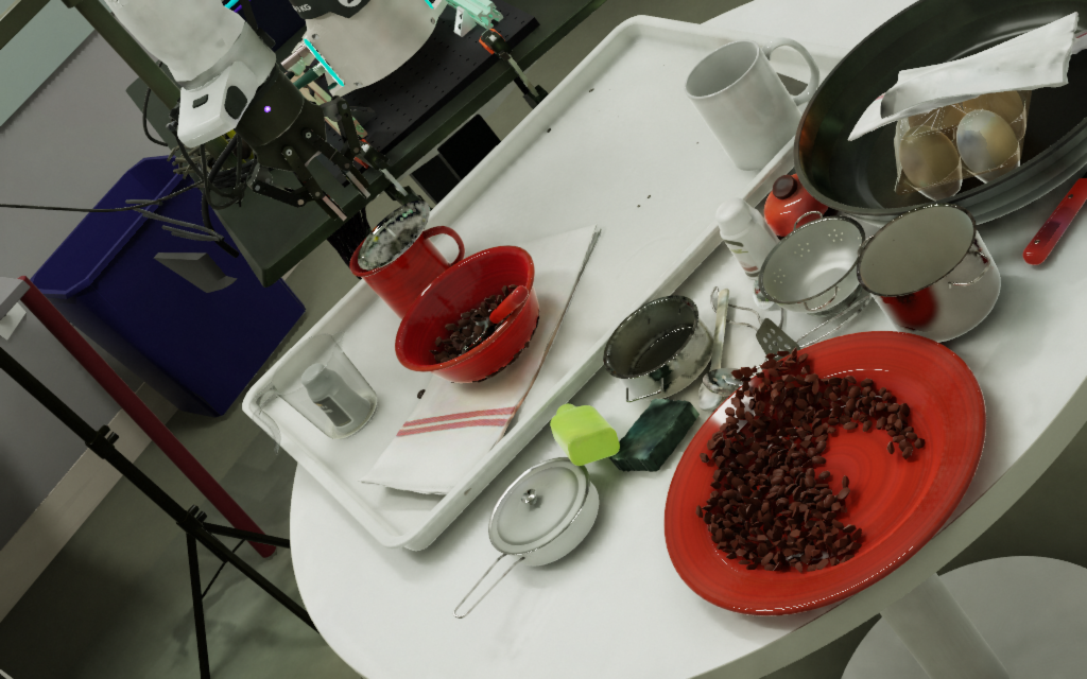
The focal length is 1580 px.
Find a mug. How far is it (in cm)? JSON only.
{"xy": [721, 77], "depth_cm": 152.6}
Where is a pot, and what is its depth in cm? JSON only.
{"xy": [663, 335], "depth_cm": 141.3}
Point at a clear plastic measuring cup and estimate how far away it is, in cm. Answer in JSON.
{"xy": [338, 397], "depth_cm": 156.3}
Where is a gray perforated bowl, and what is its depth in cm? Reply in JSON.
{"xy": [815, 263], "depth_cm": 133.8}
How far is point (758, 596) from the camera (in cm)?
109.9
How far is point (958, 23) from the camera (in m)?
1.441
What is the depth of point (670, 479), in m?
1.276
